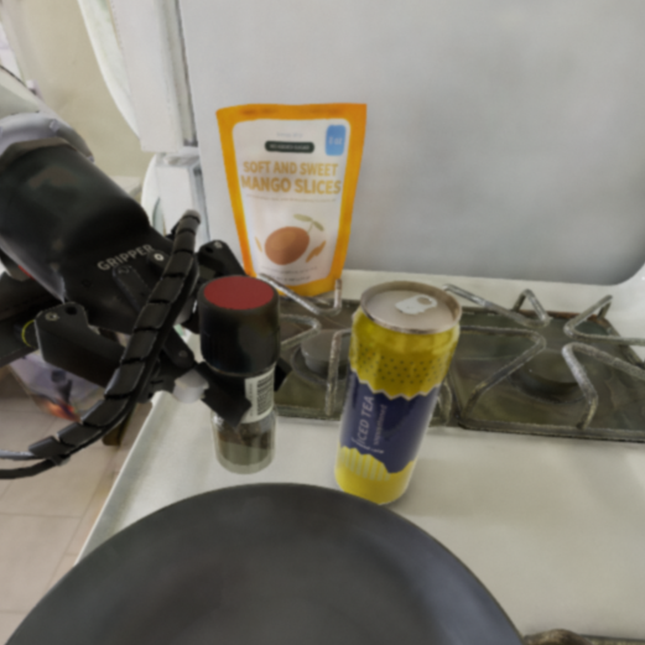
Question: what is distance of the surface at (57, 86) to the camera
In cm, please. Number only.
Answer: 157.3

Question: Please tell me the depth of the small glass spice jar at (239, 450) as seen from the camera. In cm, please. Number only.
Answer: 23.6

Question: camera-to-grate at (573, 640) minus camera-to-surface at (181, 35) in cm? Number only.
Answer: -35.9

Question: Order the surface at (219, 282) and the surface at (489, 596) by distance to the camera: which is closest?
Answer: surface at (489, 596)

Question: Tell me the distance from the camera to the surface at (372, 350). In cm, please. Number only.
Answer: 21.1

